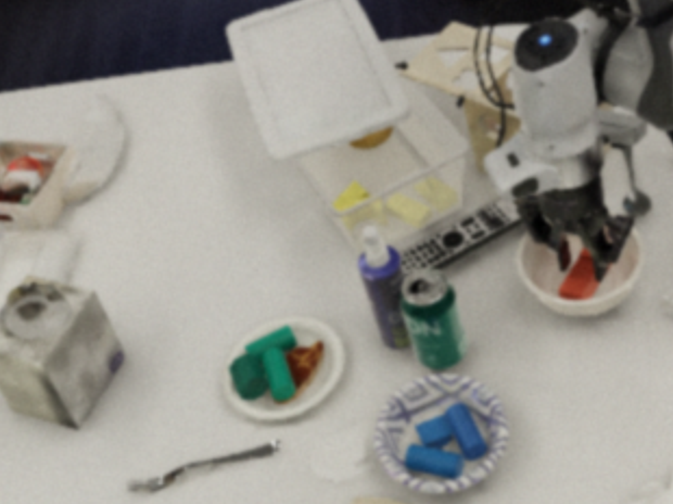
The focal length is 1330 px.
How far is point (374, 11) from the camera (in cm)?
342.8
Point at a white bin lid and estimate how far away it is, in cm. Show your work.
Location: (287, 79)
Edges: (245, 96), (383, 50)
Size in pixels = sqrt((383 - 245)^2 + (96 - 50)^2) = 145 px
Actual size: about 20.4 cm
Distance from the camera = focal length * actual size / size in pixels = 1330 * 20.4 / 145 = 187.1 cm
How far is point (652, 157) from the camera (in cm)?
178.2
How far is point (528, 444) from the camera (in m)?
1.48
